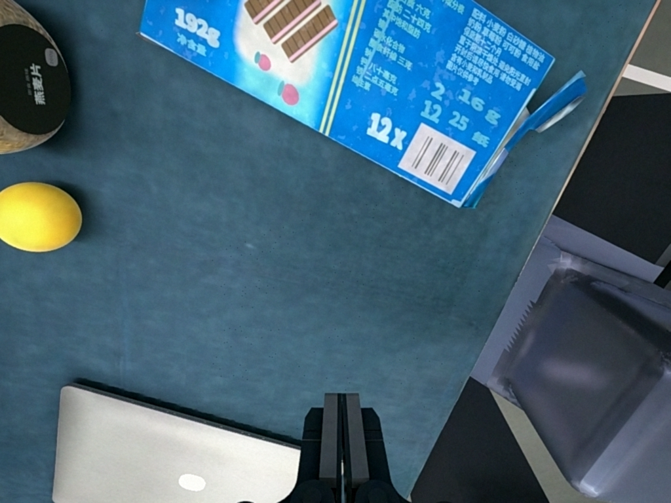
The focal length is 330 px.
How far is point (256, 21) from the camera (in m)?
0.175
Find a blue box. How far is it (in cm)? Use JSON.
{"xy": [457, 82], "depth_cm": 18.4}
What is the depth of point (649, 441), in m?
0.315
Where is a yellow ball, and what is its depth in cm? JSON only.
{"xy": [34, 209], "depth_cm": 22.1}
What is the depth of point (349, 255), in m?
0.276
